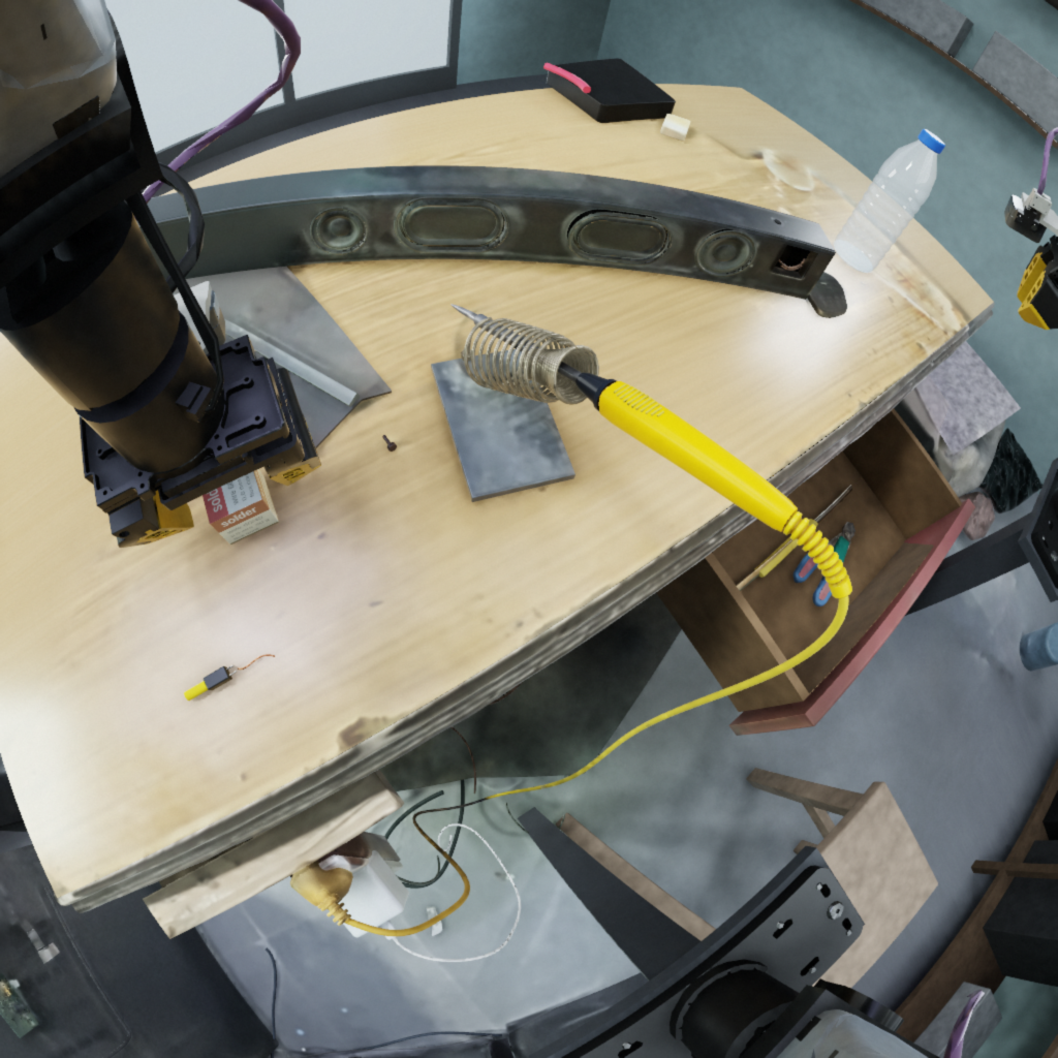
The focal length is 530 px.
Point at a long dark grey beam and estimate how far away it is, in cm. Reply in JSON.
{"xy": [661, 228], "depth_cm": 38.9}
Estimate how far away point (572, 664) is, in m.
1.095
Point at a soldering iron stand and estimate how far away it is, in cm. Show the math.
Position in the image: (497, 422)
Opposite edges: (503, 318), (542, 485)
Span in the image = √((542 - 503)² + (485 - 318)²) = 171 px
True span ≈ 10.5 cm
Distance = focal length × true span / span in the image = 530 × 10.5 / 171 = 32.5 cm
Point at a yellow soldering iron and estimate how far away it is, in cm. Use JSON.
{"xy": [748, 486], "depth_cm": 21.5}
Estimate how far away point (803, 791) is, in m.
0.828
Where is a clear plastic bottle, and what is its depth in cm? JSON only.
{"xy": [901, 196], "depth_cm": 39.4}
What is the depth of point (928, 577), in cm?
49.3
